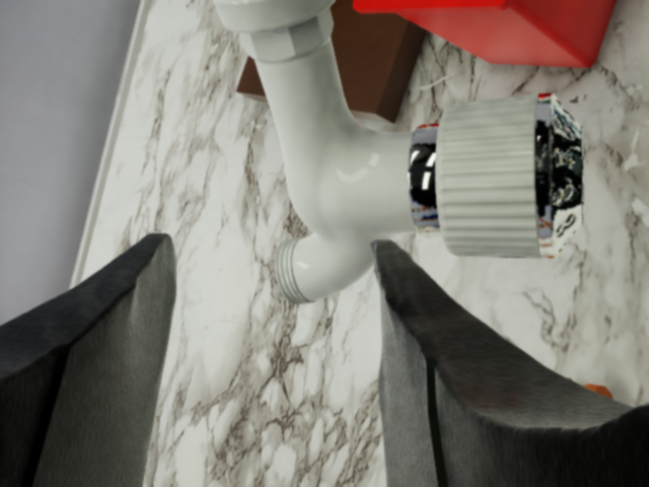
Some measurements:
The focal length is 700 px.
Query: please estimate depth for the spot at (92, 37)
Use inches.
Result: 27.8 inches
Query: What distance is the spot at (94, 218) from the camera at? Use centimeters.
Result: 70.6 centimeters
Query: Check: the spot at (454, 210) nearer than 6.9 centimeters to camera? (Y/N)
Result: N
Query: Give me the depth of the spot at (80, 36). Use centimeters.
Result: 69.7 centimeters
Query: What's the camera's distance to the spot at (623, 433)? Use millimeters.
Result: 37 millimeters
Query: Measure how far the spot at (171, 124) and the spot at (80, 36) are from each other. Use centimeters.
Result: 15.7 centimeters
